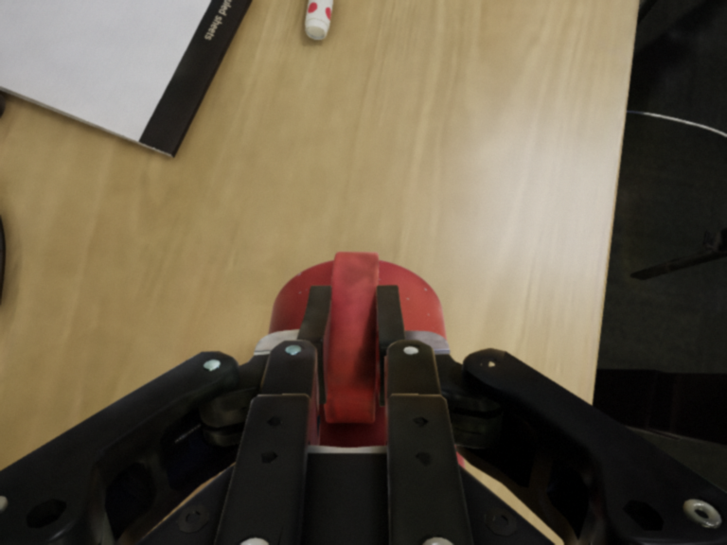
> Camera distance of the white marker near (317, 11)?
33.0 cm.
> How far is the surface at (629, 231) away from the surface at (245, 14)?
101.2 cm.
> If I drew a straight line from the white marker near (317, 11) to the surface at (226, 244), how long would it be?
17.0 cm.
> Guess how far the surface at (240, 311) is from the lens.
30.9 cm.
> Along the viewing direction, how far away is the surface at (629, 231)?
109.1 cm.
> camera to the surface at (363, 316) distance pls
15.3 cm.
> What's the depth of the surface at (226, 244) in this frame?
31.7 cm.
